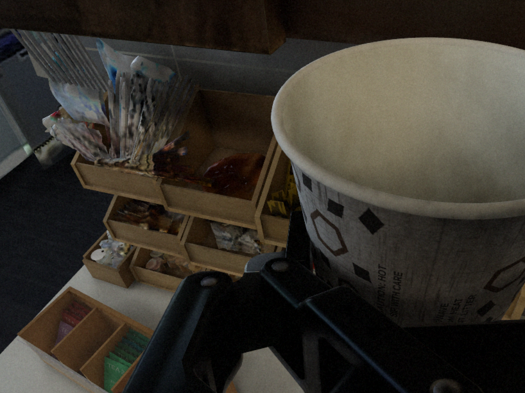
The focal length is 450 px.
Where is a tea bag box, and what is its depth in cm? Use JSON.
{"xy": [100, 351], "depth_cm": 70.5}
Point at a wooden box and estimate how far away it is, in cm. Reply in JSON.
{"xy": [113, 274], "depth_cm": 89.2}
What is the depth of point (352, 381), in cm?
8.6
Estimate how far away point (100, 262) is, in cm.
90.7
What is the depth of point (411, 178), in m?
0.180
